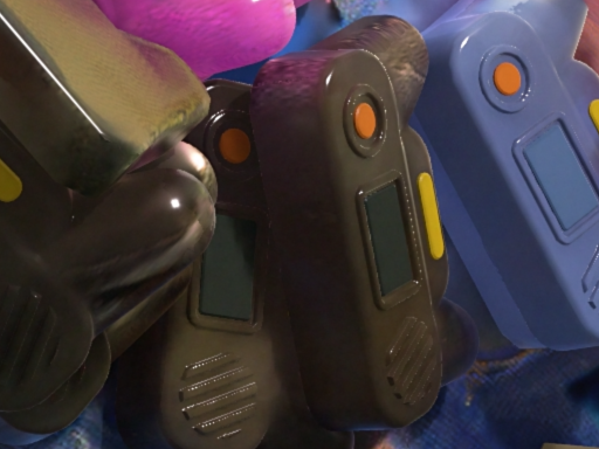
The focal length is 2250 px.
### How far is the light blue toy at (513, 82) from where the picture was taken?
67.5cm

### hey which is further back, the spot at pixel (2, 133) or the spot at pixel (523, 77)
The spot at pixel (523, 77)

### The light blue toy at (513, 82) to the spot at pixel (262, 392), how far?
12.3cm

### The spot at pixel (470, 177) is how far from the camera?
68.4cm

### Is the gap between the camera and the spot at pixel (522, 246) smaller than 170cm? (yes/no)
Yes

